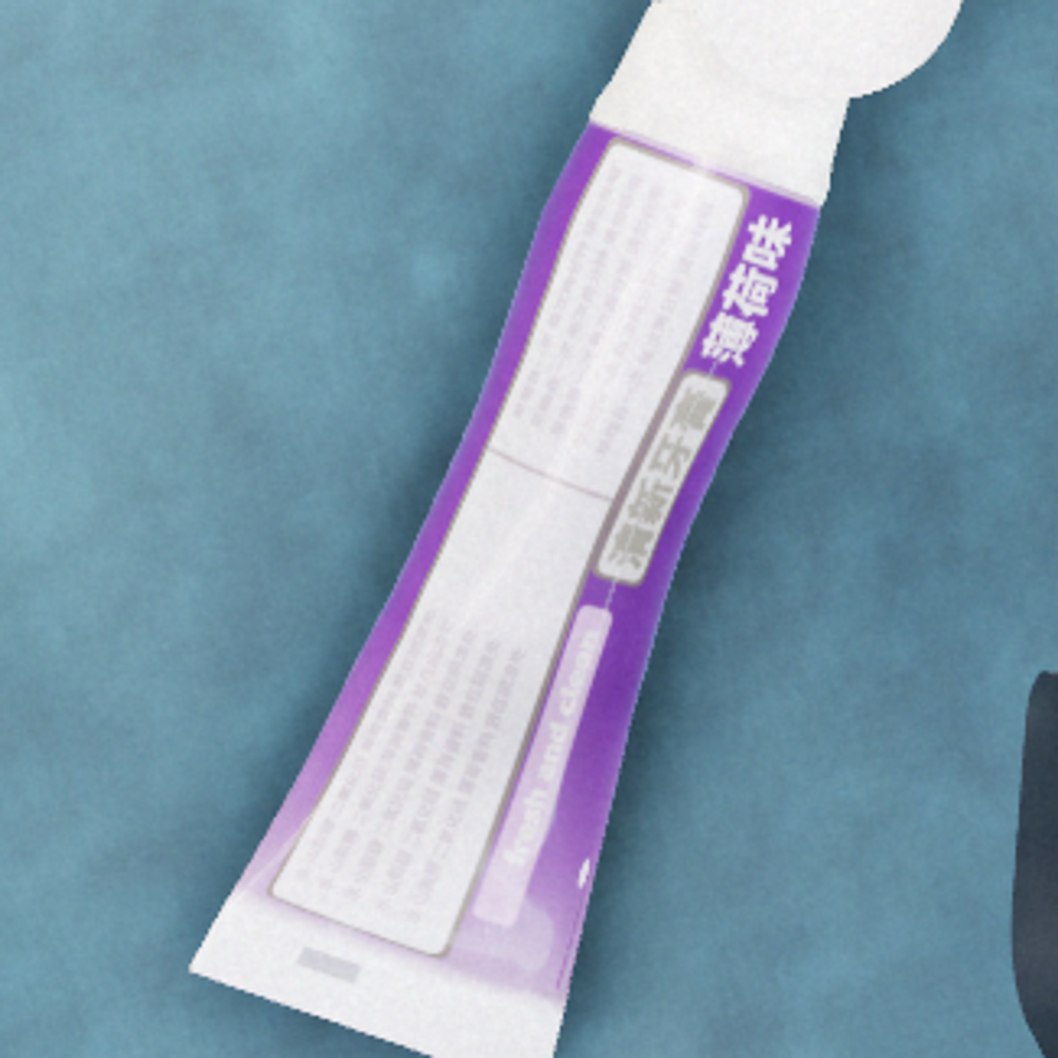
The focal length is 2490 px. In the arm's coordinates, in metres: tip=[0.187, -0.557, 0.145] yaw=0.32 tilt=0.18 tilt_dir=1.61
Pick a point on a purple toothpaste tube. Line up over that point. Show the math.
Purple toothpaste tube: at (577, 476)
Going straight down, the gripper lands at: (278, 419)
Gap right in the picture ≈ 0.038 m
Gap up in the picture ≈ -0.004 m
Picture right, in the arm's axes = (cos(yaw), sin(yaw)) = (cos(0.32), sin(0.32)) = (0.949, 0.315)
Picture up, in the arm's axes = (-sin(yaw), cos(yaw)) = (-0.315, 0.949)
Move = gap right × picture right + gap up × picture up = 0.038 × (0.949, 0.315) + (-0.004) × (-0.315, 0.949) = (0.037, 0.008) m
Goal = tip + move = (0.187, -0.557) + (0.037, 0.008) = (0.224, -0.549) m
Distance to move = √(0.037² + 0.008²) = 0.038 m
Lined up to begin with (within 0.02 m)? 0.038 ≥ 0.02, so no
